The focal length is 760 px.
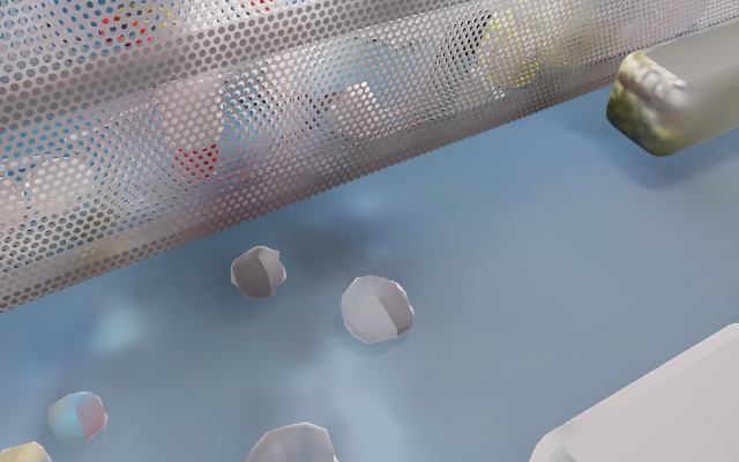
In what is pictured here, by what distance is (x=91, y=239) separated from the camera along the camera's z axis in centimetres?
89.6

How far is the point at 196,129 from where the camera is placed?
0.904 metres

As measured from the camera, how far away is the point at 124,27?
1.236m

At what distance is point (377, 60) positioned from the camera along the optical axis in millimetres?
1221

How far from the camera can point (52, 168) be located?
0.882 metres
